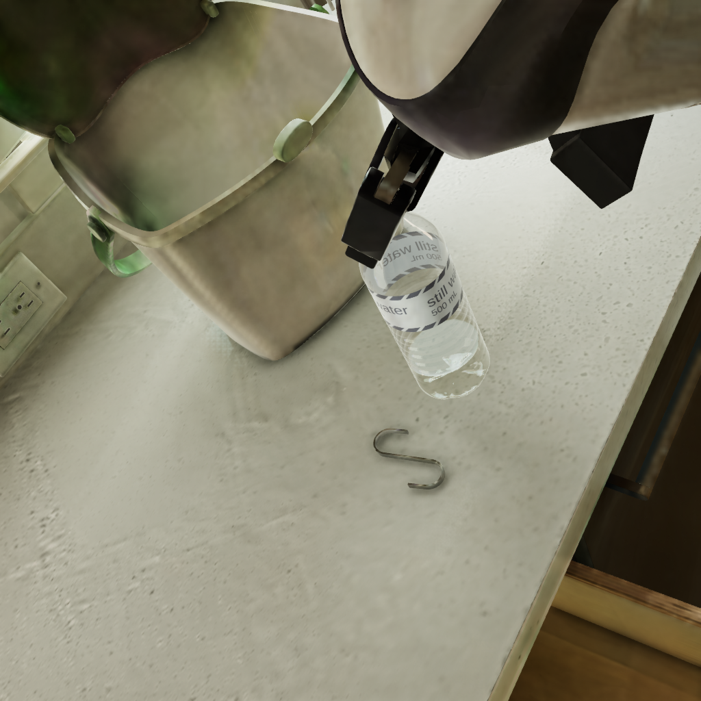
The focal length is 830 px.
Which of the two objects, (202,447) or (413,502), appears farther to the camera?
(202,447)

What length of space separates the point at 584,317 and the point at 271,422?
27.9 centimetres

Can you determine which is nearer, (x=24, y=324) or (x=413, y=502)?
(x=413, y=502)

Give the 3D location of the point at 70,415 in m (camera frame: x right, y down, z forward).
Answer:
(-0.281, 0.065, 0.833)

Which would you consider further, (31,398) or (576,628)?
(31,398)

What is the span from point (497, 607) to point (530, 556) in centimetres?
4.2

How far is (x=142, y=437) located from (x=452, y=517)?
0.320m

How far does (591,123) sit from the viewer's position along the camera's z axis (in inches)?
10.25

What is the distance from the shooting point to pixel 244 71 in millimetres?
794

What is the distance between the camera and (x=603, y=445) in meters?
0.596

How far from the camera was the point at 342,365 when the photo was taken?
2.425 feet

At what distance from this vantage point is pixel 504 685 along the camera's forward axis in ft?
1.751

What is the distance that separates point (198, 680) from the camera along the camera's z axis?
596 millimetres

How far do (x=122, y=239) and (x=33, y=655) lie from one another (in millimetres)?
498

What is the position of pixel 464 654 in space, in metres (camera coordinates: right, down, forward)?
(0.074, 0.197, 0.538)

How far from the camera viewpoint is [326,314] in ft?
2.525

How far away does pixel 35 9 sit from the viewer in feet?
2.236

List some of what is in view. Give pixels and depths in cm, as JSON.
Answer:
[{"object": "clear plastic water bottle", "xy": [436, 330], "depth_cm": 59.7}]
